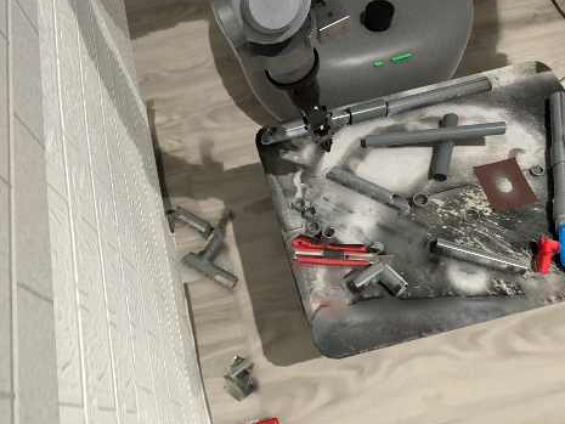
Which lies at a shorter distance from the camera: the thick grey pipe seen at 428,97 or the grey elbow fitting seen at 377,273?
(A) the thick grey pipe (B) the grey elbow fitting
(B) the grey elbow fitting
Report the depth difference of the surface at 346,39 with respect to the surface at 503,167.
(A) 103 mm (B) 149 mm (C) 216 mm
(B) 149 mm
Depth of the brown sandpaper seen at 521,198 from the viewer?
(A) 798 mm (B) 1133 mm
(A) 798 mm
